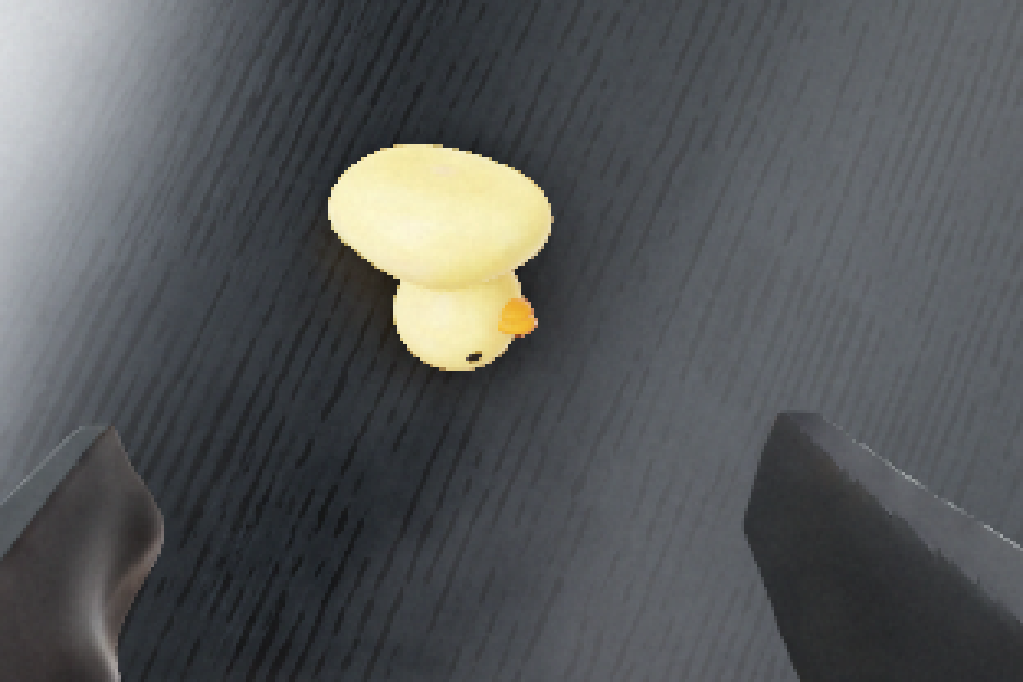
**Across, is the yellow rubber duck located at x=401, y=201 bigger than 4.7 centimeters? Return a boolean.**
False

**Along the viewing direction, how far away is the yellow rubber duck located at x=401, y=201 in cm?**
About 13 centimeters

